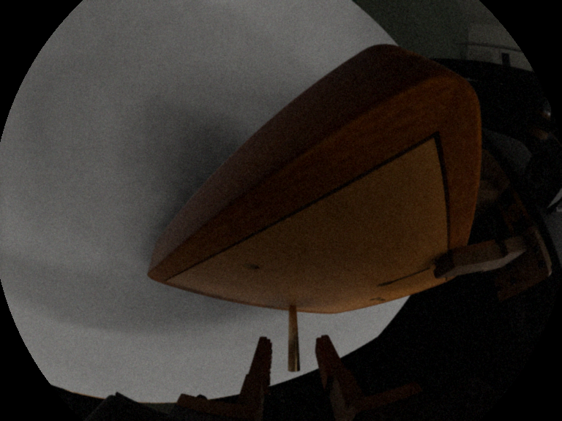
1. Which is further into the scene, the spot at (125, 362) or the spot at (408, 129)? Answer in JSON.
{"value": "spot at (125, 362)"}
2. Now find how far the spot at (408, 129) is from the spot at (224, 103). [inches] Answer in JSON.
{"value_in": 3.2}
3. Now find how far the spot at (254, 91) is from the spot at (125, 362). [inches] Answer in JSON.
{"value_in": 9.7}
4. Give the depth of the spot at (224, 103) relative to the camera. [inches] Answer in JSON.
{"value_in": 3.1}
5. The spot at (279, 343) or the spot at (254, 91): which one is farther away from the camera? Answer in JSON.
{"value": "spot at (279, 343)"}
